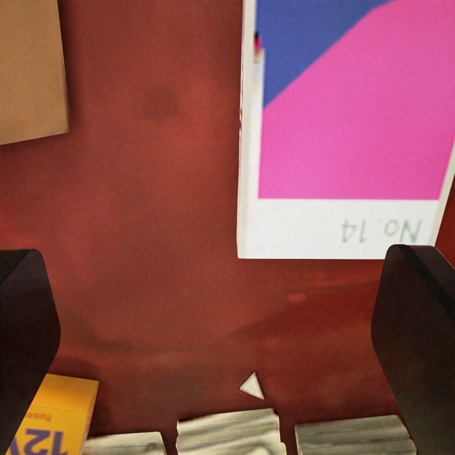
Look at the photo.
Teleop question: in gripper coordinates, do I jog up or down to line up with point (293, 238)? down
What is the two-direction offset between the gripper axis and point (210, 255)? 8 mm left, 88 mm down
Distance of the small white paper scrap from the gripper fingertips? about 243 mm
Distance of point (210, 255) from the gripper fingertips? about 174 mm
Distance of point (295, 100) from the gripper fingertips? about 115 mm
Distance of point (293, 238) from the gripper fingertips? about 126 mm
